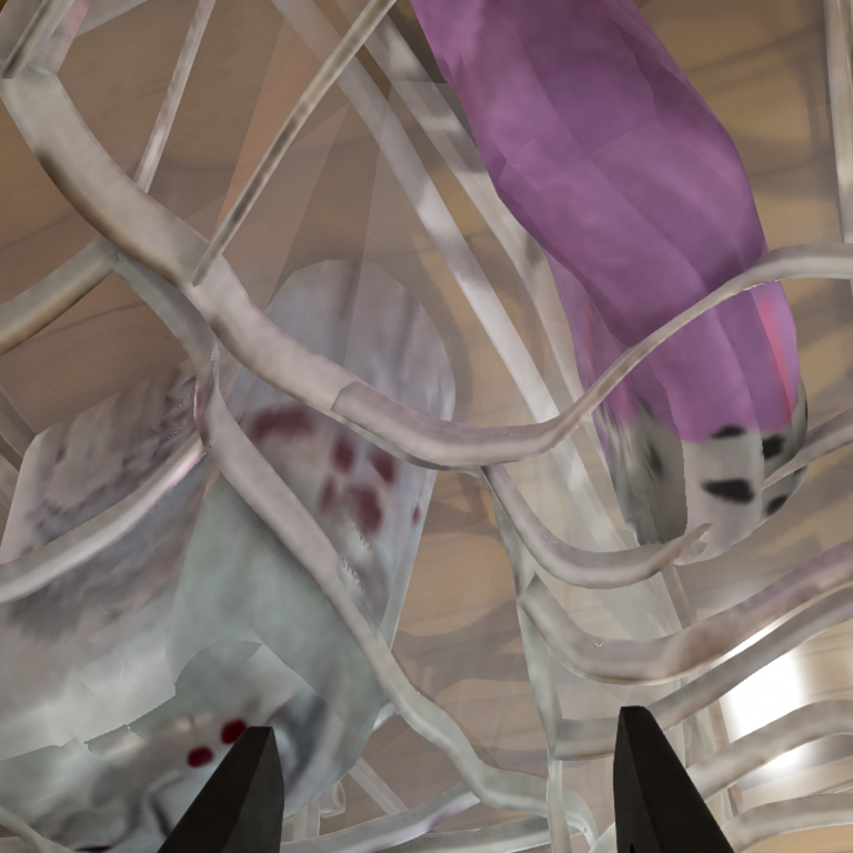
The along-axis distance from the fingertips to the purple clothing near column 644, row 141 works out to 3.7 cm.
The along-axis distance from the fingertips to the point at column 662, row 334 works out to 3.4 cm.
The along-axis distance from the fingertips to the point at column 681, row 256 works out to 3.4 cm.
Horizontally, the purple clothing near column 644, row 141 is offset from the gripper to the right.
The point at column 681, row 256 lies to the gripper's right.
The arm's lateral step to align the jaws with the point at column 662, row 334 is 2.7 cm right.
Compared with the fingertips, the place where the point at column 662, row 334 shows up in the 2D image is higher.
